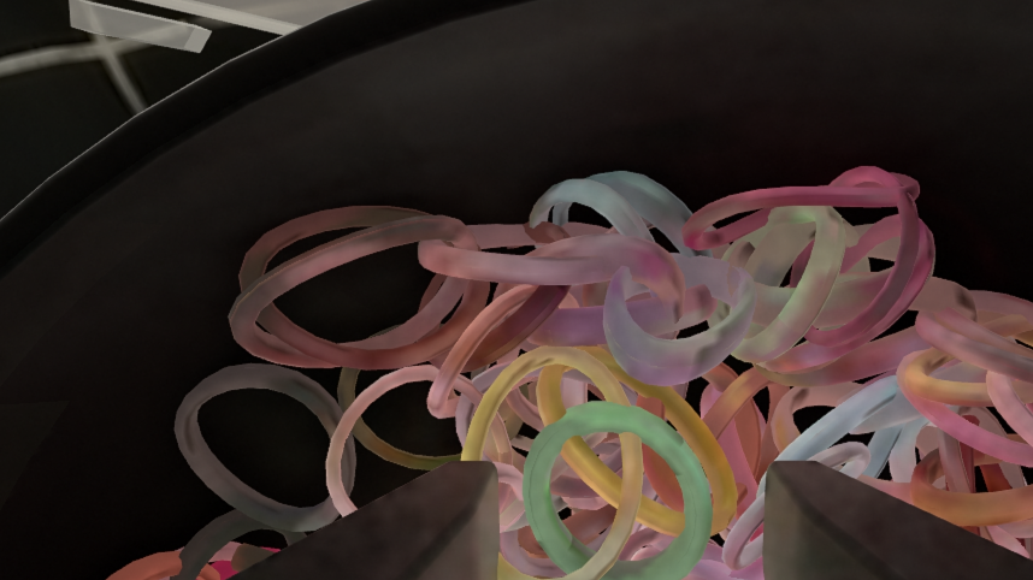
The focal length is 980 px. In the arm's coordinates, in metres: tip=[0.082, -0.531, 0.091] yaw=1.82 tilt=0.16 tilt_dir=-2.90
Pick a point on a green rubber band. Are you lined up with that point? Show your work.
Green rubber band: at (636, 422)
Spot straight below the gripper: (628, 497)
Error right in the image ≈ 0.001 m
Error up in the image ≈ 0.006 m
Image right, in the arm's axes = (cos(yaw), sin(yaw)) = (cos(1.82), sin(1.82)) = (-0.247, 0.969)
Image up, in the arm's axes = (-sin(yaw), cos(yaw)) = (-0.969, -0.247)
Move = error right · image right + error up · image up = 0.001 · (-0.247, 0.969) + 0.006 · (-0.969, -0.247) = (-0.006, -0.001) m
Target = tip + move = (0.082, -0.531) + (-0.006, -0.001) = (0.076, -0.532) m
Length of the move = √((-0.006)² + (-0.001)²) = 0.006 m
Lined up (within 0.02 m)? 0.006 < 0.02, so yes
